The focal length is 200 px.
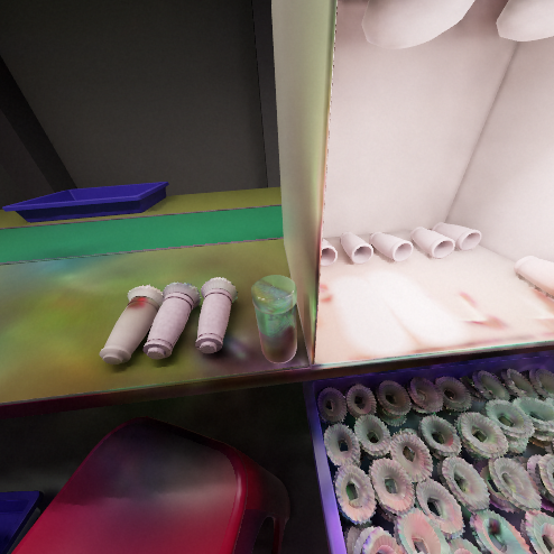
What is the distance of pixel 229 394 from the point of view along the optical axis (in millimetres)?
951

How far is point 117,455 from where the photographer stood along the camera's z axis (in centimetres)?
41.0

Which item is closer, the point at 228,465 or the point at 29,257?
the point at 228,465

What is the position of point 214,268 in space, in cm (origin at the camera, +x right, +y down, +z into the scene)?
(-15.7, -2.2, 51.6)

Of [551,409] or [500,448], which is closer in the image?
[500,448]

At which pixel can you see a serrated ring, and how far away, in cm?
[500, 445], 34.8 cm

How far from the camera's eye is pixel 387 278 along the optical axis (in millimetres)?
410

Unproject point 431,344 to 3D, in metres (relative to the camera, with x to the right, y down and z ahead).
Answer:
(0.215, 0.094, 0.280)

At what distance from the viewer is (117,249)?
2.167ft

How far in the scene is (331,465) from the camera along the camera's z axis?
0.404 meters

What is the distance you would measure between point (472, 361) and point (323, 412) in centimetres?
35.6

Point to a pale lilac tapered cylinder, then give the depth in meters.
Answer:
(174, 308), 0.331 meters

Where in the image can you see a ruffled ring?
[417, 528]

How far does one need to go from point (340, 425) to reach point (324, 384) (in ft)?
0.255

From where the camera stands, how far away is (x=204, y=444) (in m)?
0.420

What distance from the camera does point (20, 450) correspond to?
83.2 centimetres

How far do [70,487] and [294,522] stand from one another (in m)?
0.616

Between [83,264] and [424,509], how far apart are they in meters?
0.920

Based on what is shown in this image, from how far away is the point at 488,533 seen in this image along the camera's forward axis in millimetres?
316

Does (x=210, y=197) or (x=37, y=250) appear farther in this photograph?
(x=210, y=197)
